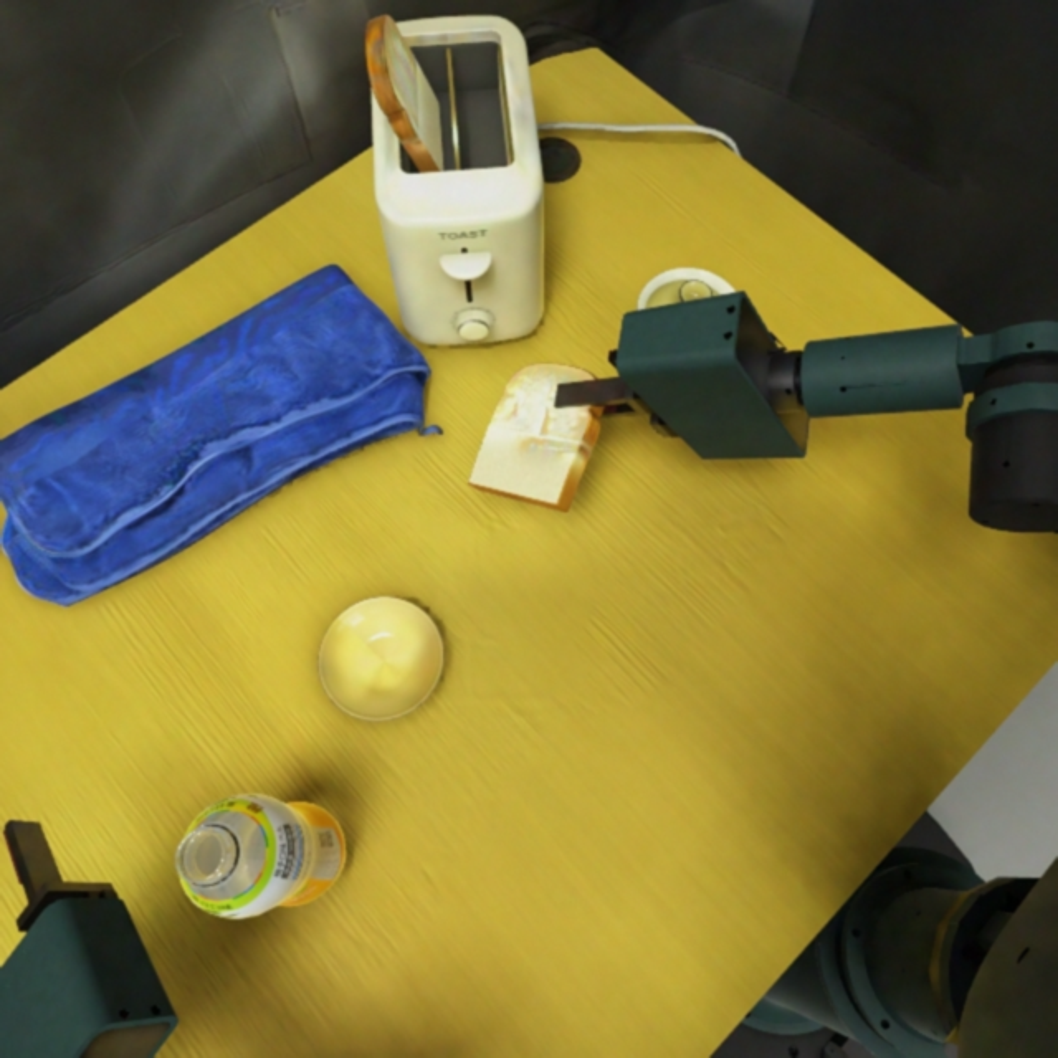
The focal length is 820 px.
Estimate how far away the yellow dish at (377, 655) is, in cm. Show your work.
Actual size ≈ 9.7 cm
Edges: (317, 658), (444, 658)
Size in pixels = 444 − 317 = 127 px
Depth = focal length × actual size / size in pixels = 820 × 9.7 / 127 = 62.6 cm
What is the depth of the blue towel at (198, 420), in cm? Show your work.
Actual size ≈ 15.7 cm
Edges: (167, 353), (241, 512)
Size in pixels = √((241 − 167)² + (512 − 353)²) = 175 px
Depth = focal length × actual size / size in pixels = 820 × 15.7 / 175 = 73.6 cm
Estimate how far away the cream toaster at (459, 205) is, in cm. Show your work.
Actual size ≈ 26.3 cm
Edges: (449, 16), (467, 343)
Size in pixels = √((467 − 449)² + (343 − 16)²) = 327 px
Depth = focal length × actual size / size in pixels = 820 × 26.3 / 327 = 66.0 cm
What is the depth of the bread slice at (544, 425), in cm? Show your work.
Actual size ≈ 10.5 cm
Edges: (517, 500), (567, 365)
Size in pixels = √((567 − 517)² + (500 − 365)²) = 144 px
Depth = focal length × actual size / size in pixels = 820 × 10.5 / 144 = 59.8 cm
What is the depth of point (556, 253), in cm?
78.9
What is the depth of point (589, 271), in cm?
78.1
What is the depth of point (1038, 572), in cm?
67.1
